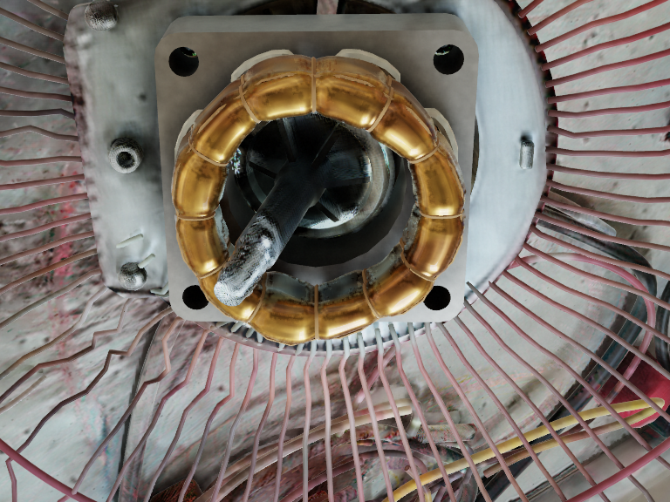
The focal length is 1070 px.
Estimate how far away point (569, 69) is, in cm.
32.9
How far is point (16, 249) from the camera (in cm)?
27.9
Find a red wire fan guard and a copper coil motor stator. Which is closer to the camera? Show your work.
Red wire fan guard: at (519, 179), depth ≈ 23.1 cm
Copper coil motor stator: at (417, 261), depth ≈ 19.9 cm
Depths: 19.9 < 23.1
Closer: copper coil motor stator
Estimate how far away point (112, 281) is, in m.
0.245
